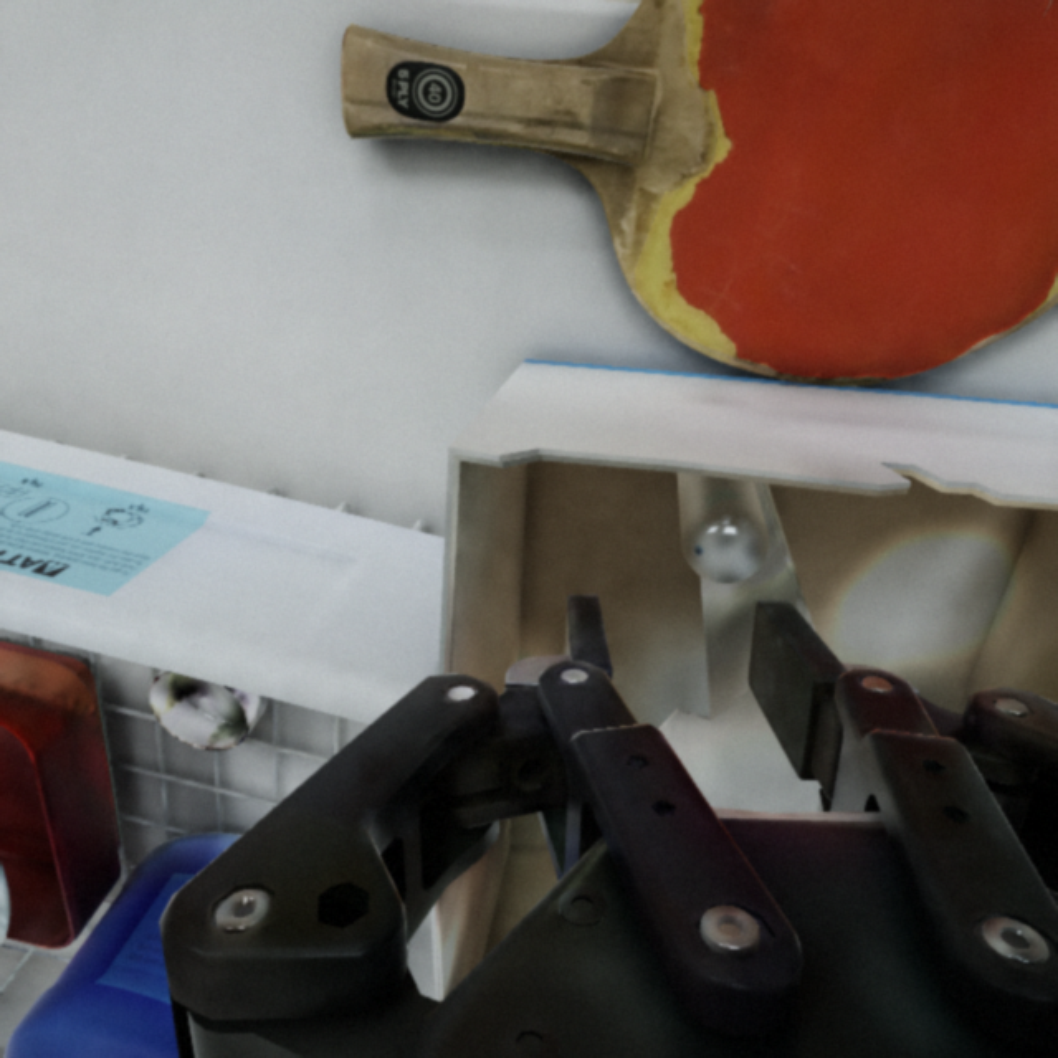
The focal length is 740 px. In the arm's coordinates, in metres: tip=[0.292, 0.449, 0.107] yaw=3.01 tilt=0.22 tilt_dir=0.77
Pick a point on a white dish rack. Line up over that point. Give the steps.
White dish rack: pixel (70, 569)
Spot straight below the gripper: (667, 426)
Error right in the picture ~ -0.187 m
Error up in the picture ~ -0.023 m
Picture right, in the arm's axes = (cos(yaw), sin(yaw)) = (cos(3.01), sin(3.01)) = (-0.991, 0.131)
Picture up, in the arm's axes = (-sin(yaw), cos(yaw)) = (-0.131, -0.991)
Move = error right * picture right + error up * picture up = -0.187 * (-0.991, 0.131) + (-0.023) * (-0.131, -0.991) = (0.188, -0.002) m
Target = tip + move = (0.292, 0.449) + (0.188, -0.002) = (0.480, 0.447) m
Length of the move = sqrt(0.188**2 + (-0.002)**2) = 0.188 m
Lined up already (within 0.02 m)? 0.188 >= 0.02, so no
